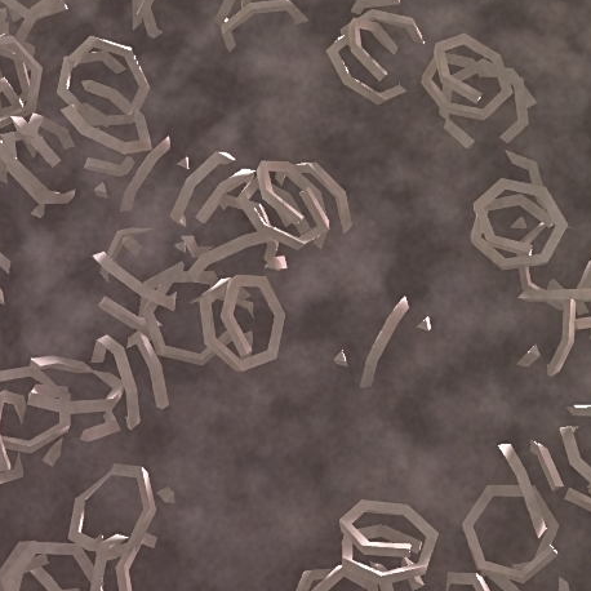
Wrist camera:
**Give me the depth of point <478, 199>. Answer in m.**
0.10 m

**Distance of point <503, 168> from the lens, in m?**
0.10 m

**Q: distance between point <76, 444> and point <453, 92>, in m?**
0.03 m

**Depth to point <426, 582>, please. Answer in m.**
0.10 m

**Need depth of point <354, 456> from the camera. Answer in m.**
0.10 m

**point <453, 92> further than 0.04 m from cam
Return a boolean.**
true

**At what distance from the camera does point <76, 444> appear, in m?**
0.10 m

